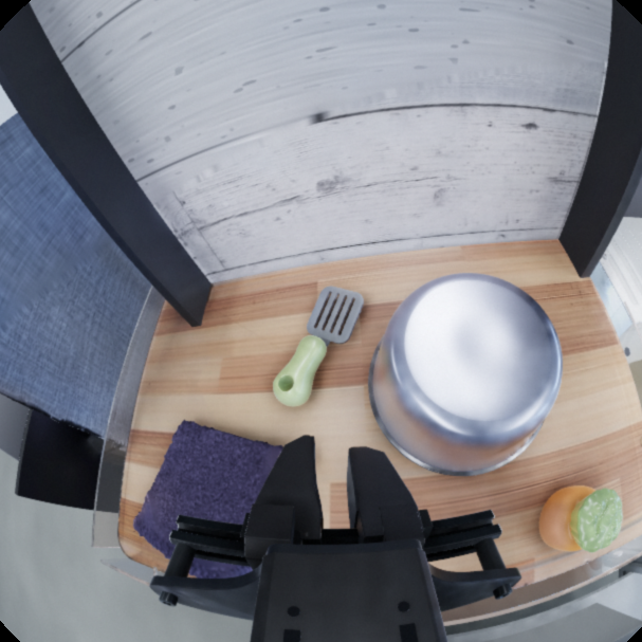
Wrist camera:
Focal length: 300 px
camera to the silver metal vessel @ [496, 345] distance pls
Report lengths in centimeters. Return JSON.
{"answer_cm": 12.8}
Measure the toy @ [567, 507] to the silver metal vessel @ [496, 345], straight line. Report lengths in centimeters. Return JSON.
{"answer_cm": 9.6}
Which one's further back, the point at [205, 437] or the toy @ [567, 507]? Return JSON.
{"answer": "point at [205, 437]"}
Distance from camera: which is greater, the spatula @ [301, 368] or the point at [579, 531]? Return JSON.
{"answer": "spatula @ [301, 368]"}
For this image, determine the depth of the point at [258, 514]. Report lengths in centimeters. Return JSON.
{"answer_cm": 6.9}
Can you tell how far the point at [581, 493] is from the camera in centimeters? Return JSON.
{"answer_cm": 9.4}
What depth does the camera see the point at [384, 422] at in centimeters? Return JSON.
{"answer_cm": 16.4}
